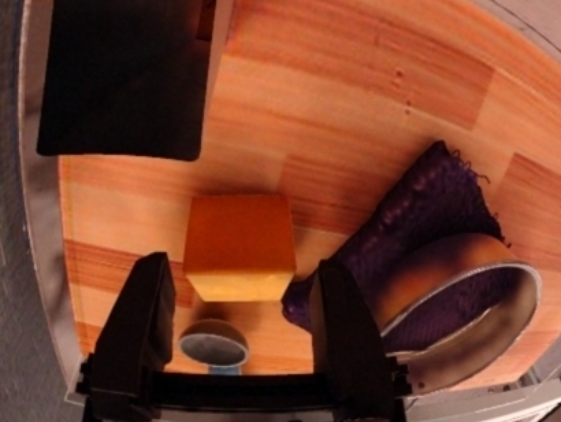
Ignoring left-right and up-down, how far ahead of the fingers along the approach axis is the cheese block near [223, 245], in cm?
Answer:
0.6cm
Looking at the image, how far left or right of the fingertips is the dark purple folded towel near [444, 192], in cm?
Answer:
right: 8.1cm
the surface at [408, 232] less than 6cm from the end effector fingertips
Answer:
no
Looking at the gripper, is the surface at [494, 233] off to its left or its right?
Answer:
right
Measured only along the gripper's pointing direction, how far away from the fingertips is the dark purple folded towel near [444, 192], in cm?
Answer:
2.3cm
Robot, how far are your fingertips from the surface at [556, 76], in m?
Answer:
0.170m
